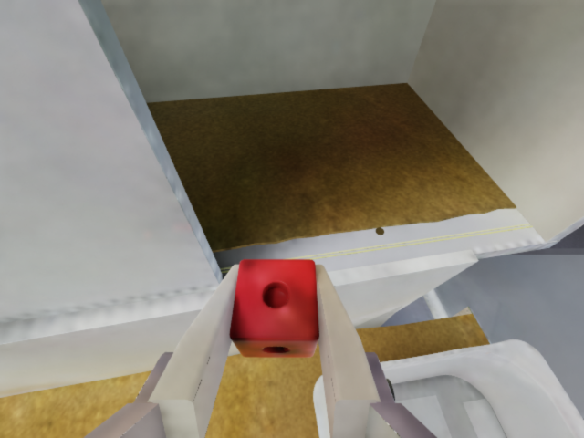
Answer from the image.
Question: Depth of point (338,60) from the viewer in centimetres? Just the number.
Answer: 42.7

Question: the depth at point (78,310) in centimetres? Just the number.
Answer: 22.7

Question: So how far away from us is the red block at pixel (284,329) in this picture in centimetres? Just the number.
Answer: 9.9

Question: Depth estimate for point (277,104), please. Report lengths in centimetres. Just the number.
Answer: 42.9

